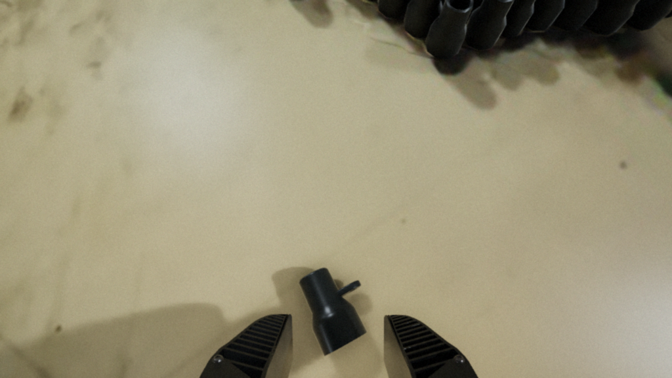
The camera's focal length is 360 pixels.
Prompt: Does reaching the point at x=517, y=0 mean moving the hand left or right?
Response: I'm going with right.

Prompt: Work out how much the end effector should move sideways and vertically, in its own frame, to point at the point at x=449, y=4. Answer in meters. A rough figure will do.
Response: Go 0.07 m to the right and 0.18 m up.

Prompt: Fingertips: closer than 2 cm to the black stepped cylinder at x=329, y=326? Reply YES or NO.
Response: YES.

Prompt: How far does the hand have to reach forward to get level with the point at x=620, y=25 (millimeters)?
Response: About 114 mm along the axis.

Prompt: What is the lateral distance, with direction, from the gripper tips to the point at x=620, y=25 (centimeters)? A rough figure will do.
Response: About 21 cm to the right.

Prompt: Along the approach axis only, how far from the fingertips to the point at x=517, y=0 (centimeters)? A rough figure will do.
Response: 10 cm forward.

